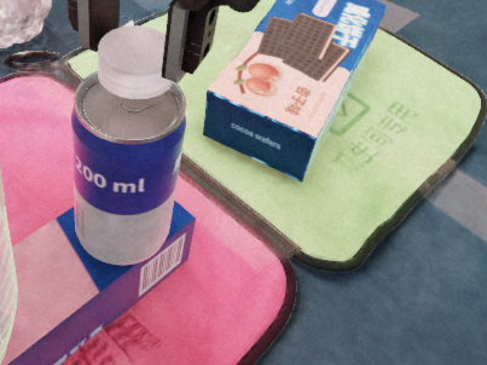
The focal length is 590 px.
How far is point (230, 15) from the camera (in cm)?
60.5
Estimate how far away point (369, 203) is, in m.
0.450
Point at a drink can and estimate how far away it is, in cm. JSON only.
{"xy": [137, 206], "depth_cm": 28.7}
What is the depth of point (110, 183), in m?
0.274
